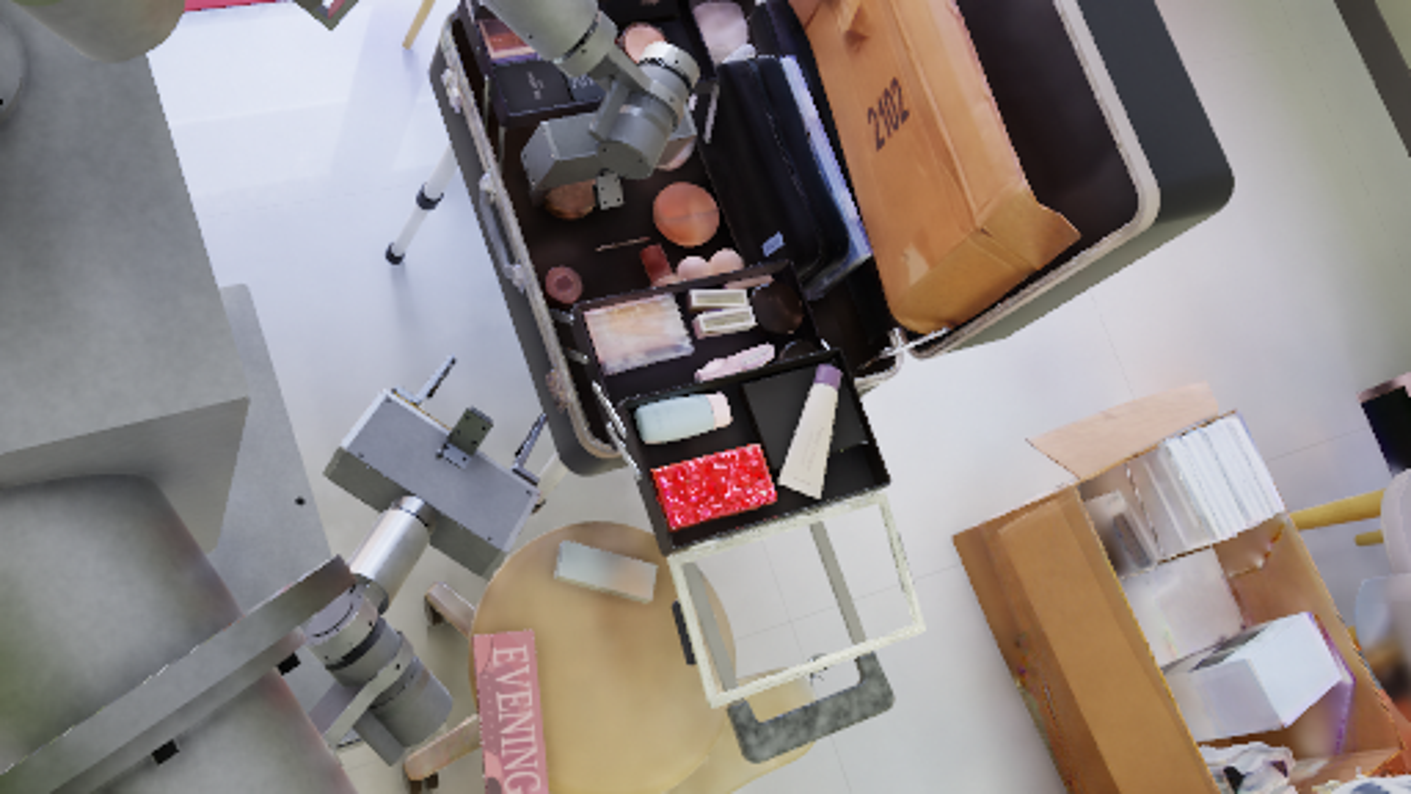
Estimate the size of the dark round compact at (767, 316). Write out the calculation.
Real size: about 6.4 cm
Endpoints: (753, 330), (793, 291)
Size in the image = sqrt((793 - 753)^2 + (330 - 291)^2) = 56 px
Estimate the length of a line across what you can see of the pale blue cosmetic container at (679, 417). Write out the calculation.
Real size: about 8.3 cm
Endpoints: (636, 426), (713, 411)
Size in the image = sqrt((713 - 636)^2 + (426 - 411)^2) = 78 px
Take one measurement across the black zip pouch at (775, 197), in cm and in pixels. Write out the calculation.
Real size: about 27.5 cm
Endpoints: (722, 60), (810, 286)
Size in the image = sqrt((810 - 722)^2 + (286 - 60)^2) = 243 px
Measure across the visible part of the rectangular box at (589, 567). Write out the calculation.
Real size: about 11.6 cm
Endpoints: (556, 559), (652, 584)
Size in the image = sqrt((652 - 556)^2 + (584 - 559)^2) = 99 px
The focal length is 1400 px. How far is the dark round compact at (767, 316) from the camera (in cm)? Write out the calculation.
Depth = focal length * real size / size in the image = 1400 * 6.4 / 56 = 160.0 cm
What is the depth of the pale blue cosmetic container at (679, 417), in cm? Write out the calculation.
Depth = focal length * real size / size in the image = 1400 * 8.3 / 78 = 149.0 cm
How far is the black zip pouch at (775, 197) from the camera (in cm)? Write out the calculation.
Depth = focal length * real size / size in the image = 1400 * 27.5 / 243 = 158.4 cm
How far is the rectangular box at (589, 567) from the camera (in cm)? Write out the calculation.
Depth = focal length * real size / size in the image = 1400 * 11.6 / 99 = 164.0 cm
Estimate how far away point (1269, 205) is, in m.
2.792
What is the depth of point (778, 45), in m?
1.666
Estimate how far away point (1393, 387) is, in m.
2.633
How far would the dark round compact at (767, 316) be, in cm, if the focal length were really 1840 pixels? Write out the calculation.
Depth = focal length * real size / size in the image = 1840 * 6.4 / 56 = 210.3 cm
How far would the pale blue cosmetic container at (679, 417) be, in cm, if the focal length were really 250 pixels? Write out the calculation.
Depth = focal length * real size / size in the image = 250 * 8.3 / 78 = 26.6 cm
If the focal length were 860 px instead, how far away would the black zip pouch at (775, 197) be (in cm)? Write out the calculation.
Depth = focal length * real size / size in the image = 860 * 27.5 / 243 = 97.3 cm
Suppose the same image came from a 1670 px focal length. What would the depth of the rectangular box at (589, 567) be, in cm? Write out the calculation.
Depth = focal length * real size / size in the image = 1670 * 11.6 / 99 = 195.7 cm
